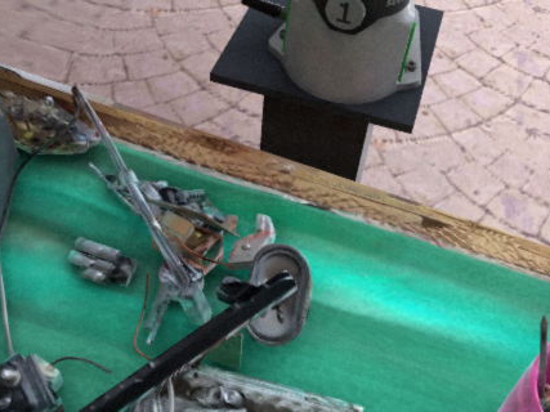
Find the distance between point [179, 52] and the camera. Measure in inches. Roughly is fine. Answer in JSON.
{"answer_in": 82}
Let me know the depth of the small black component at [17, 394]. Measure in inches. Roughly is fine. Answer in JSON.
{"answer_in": 21}
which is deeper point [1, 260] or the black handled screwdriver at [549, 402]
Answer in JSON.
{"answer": "point [1, 260]"}
